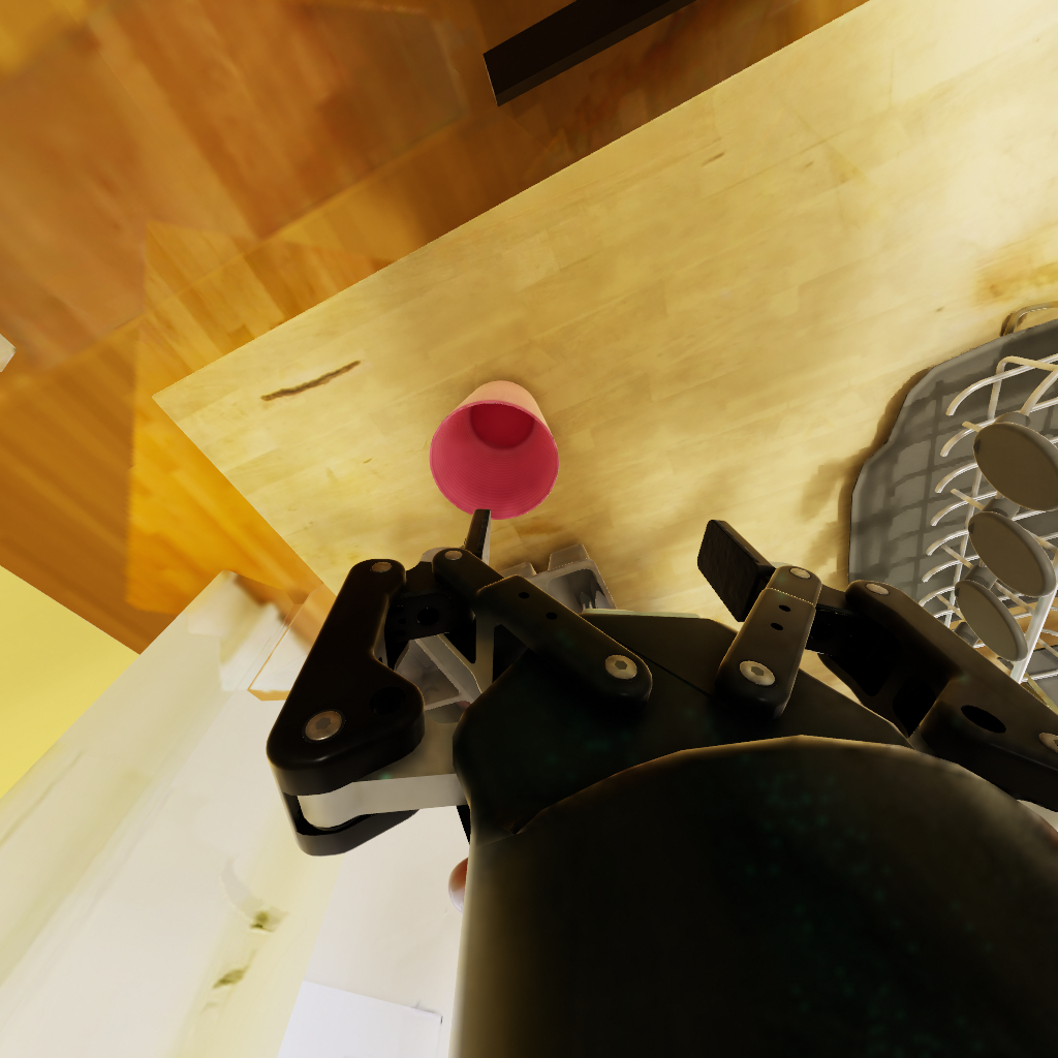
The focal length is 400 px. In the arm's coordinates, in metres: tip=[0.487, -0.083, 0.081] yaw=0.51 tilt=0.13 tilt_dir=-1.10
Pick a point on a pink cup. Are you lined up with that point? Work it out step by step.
Pink cup: at (470, 448)
Spot straight below the gripper: (565, 407)
Offset right in the image ≈ -0.069 m
Offset up in the image ≈ -0.029 m
Image right, in the arm's axes = (cos(yaw), sin(yaw)) = (cos(0.51), sin(0.51)) = (0.873, 0.488)
Image up, in the arm's axes = (-sin(yaw), cos(yaw)) = (-0.488, 0.873)
Move = offset right × image right + offset up × image up = -0.069 × (0.873, 0.488) + (-0.029) × (-0.488, 0.873) = (-0.046, -0.059) m
New position = tip + move = (0.487, -0.083) + (-0.046, -0.059) = (0.441, -0.142) m
Length of the move = √((-0.046)² + (-0.059)²) = 0.075 m
Lined up (within 0.02 m)? 0.075 ≥ 0.02, so no
